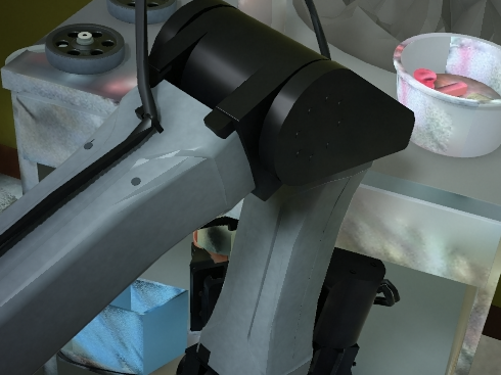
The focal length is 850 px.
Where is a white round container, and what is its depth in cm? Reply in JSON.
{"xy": [494, 61], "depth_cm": 60.2}
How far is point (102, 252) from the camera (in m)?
0.362
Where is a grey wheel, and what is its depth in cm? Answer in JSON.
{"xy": [92, 45], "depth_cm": 60.3}
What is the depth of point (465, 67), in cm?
61.4
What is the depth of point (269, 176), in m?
0.414
